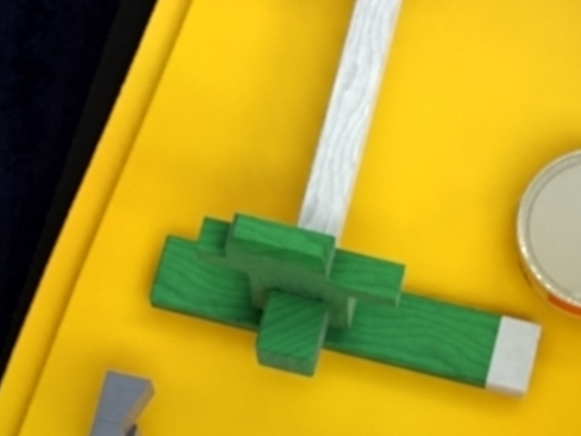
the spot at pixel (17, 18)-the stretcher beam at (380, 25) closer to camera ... stretcher beam at (380, 25)
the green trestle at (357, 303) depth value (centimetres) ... 106.6
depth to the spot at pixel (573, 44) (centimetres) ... 111.5
